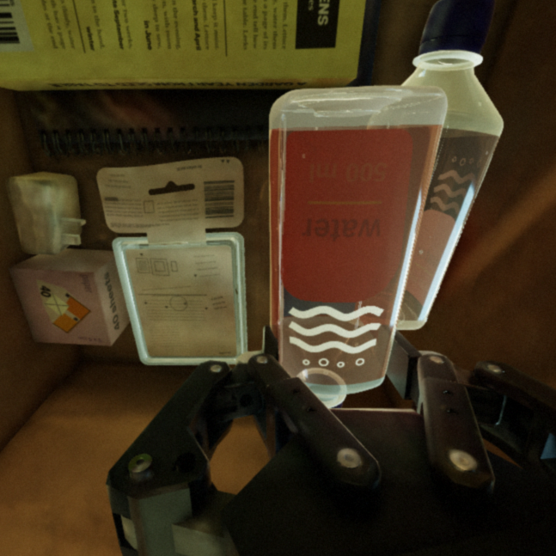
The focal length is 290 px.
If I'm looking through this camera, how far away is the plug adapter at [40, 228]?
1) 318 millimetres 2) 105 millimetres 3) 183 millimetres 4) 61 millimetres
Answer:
3
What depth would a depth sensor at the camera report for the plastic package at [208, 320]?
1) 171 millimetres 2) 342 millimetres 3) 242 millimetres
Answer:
3
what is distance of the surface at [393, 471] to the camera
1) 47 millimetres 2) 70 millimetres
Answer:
2
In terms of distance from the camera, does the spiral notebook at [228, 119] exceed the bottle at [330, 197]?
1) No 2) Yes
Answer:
2
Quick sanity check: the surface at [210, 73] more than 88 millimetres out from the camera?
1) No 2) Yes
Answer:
2
